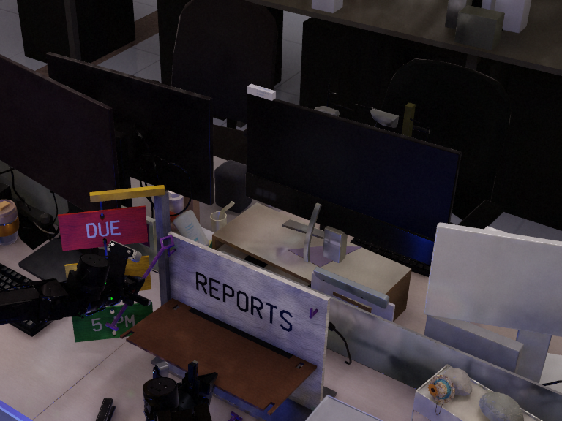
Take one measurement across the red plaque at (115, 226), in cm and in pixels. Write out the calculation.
Actual size: about 19.2 cm
Opposite edges: (60, 232), (146, 223)
Size in pixels = sqrt((146 - 60)^2 + (232 - 223)^2) = 86 px
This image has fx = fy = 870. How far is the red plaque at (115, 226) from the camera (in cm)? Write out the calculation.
Distance = focal length * actual size / size in pixels = 870 * 19.2 / 86 = 194.2 cm
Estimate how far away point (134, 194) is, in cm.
189.2
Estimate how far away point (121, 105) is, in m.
2.345
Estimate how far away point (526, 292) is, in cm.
186.3
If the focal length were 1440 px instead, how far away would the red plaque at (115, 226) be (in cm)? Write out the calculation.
Distance = focal length * actual size / size in pixels = 1440 * 19.2 / 86 = 321.5 cm
